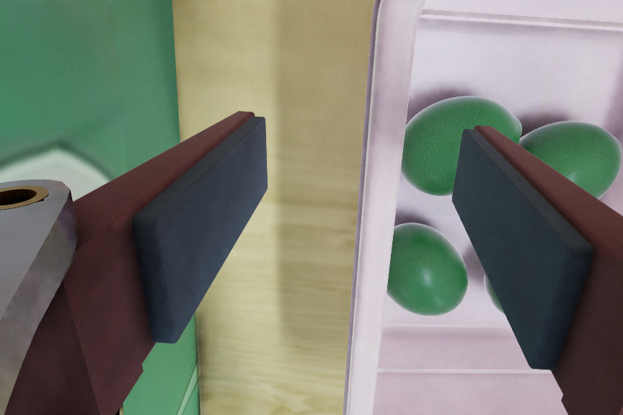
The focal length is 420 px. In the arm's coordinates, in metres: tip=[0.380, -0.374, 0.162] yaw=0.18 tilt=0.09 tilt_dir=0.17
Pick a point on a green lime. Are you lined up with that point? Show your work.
Green lime: pixel (430, 255)
Where the gripper would land: (341, 76)
Error right in the picture ≈ 0.058 m
Error up in the picture ≈ -0.098 m
Picture right, in the arm's axes = (cos(yaw), sin(yaw)) = (cos(0.18), sin(0.18)) = (0.984, 0.179)
Picture up, in the arm's axes = (-sin(yaw), cos(yaw)) = (-0.179, 0.984)
Move = error right * picture right + error up * picture up = 0.058 * (0.984, 0.179) + (-0.098) * (-0.179, 0.984) = (0.075, -0.086) m
Target = tip + move = (0.380, -0.374) + (0.075, -0.086) = (0.455, -0.460) m
Distance to move = sqrt(0.075^2 + (-0.086)^2) = 0.114 m
Lined up (within 0.02 m)? 0.114 >= 0.02, so no
